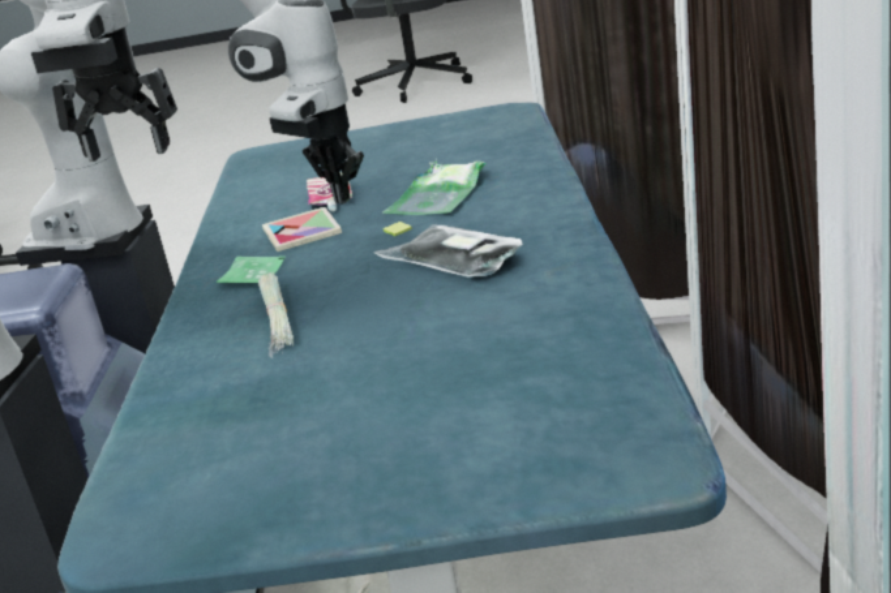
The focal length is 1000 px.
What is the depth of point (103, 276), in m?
1.853
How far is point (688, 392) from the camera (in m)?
1.122
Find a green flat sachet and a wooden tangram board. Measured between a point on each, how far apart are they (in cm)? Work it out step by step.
Green flat sachet: pixel (247, 265), depth: about 163.9 cm
Wooden tangram board: pixel (302, 241), depth: about 170.2 cm
Difference in the image plane: about 9.2 cm
Depth difference = 170.2 - 163.9 = 6.3 cm
Total distance = sqrt(difference in the image plane^2 + depth difference^2) = sqrt(9.2^2 + 6.3^2) = 11.2 cm
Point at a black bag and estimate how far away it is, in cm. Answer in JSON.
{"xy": [433, 244], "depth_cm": 154.5}
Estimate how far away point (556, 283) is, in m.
1.415
